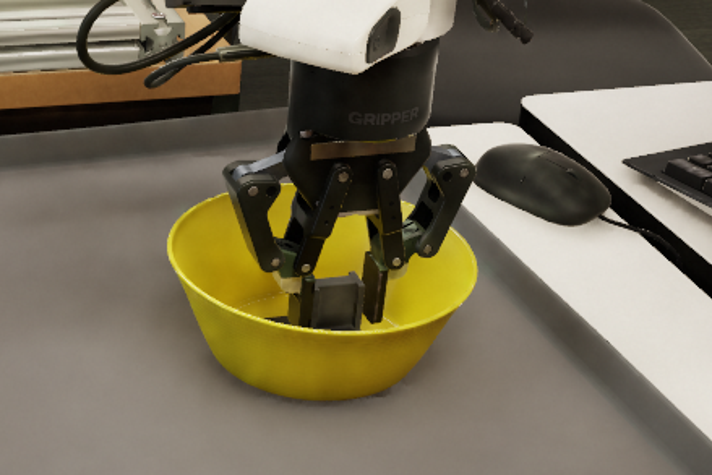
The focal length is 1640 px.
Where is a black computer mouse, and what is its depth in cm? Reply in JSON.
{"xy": [527, 172], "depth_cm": 116.0}
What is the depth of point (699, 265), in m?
1.106
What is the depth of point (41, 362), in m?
0.934
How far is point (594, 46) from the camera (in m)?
2.156
